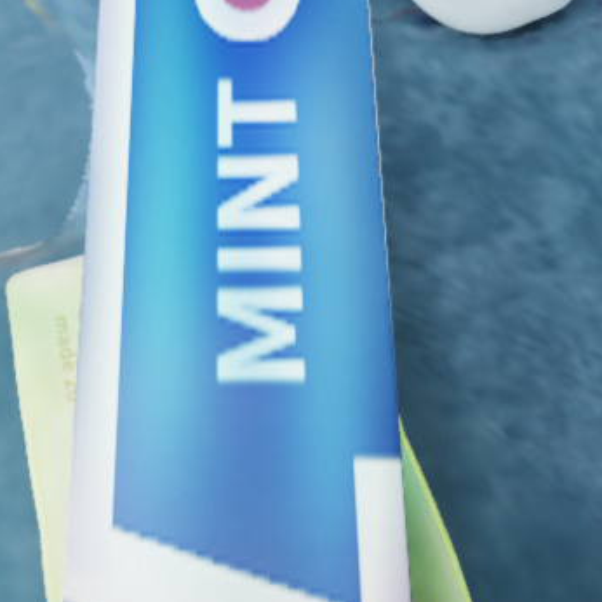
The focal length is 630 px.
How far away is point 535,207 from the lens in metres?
0.23

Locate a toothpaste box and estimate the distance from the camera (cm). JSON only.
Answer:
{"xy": [218, 58], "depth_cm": 11.4}

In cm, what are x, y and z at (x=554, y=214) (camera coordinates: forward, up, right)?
(22.9, 3.1, 9.0)

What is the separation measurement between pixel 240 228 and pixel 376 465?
0.04 meters

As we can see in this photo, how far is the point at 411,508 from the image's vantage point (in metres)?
0.14

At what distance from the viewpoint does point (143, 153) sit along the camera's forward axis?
109 mm

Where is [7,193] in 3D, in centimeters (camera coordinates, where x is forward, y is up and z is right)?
(22.3, 3.9, -10.6)

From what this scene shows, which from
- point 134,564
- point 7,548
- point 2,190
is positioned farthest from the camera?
point 2,190

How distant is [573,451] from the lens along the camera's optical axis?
0.21 metres

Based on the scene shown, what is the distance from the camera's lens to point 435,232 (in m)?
0.23

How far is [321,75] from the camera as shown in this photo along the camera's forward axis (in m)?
0.11

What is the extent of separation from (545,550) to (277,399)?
14.5cm

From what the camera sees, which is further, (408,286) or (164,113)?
(408,286)

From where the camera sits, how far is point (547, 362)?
0.22 metres

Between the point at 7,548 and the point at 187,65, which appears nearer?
the point at 187,65

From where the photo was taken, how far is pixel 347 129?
4.41 inches

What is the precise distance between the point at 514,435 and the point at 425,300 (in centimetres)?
5.4

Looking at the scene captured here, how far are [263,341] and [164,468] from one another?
0.03m
